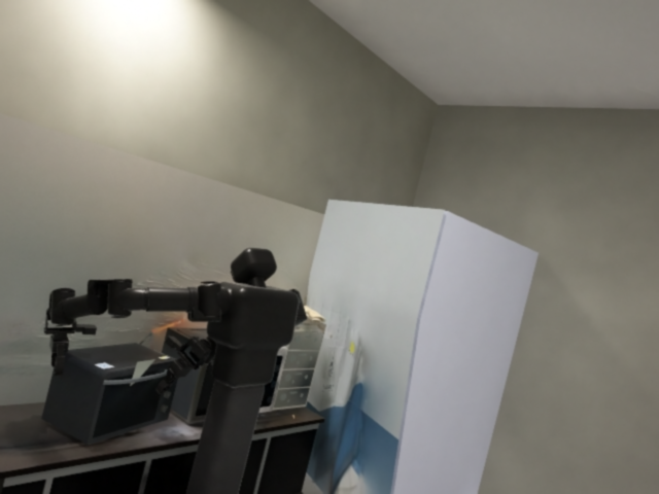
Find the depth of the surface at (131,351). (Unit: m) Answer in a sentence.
The range from the camera to the surface at (131,351) is 2.16 m.
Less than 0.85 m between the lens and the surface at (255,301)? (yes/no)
No.
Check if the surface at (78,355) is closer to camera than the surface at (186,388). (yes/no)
Yes.
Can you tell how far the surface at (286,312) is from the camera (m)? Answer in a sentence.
The surface at (286,312) appears at a camera distance of 2.03 m.
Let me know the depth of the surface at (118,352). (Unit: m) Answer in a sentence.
The surface at (118,352) lies at roughly 2.11 m from the camera.
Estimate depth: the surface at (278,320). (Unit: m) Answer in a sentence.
Looking through the camera, the surface at (278,320) is about 1.99 m away.
